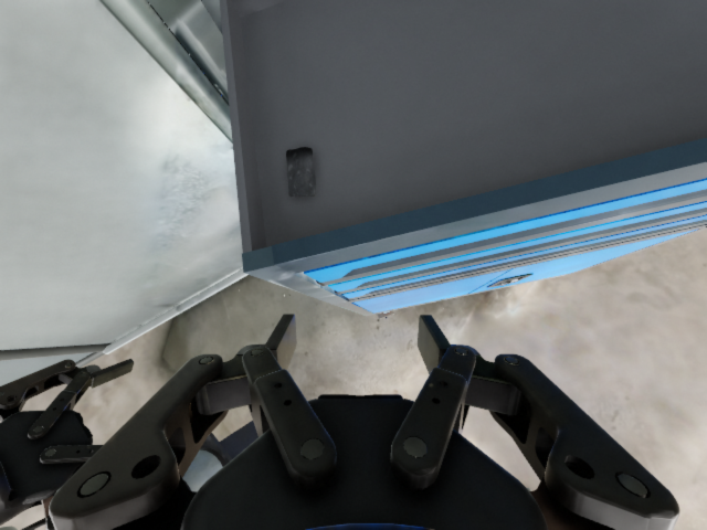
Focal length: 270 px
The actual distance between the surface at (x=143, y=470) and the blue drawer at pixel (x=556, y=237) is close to 463 millimeters.
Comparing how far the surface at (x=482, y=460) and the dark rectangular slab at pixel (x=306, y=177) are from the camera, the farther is the dark rectangular slab at pixel (x=306, y=177).
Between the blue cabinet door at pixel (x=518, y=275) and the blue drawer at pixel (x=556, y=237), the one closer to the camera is the blue drawer.
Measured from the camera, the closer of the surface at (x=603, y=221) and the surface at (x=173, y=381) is the surface at (x=173, y=381).
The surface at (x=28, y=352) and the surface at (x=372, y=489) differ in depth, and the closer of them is the surface at (x=372, y=489).
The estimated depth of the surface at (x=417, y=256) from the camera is 350 millimeters.
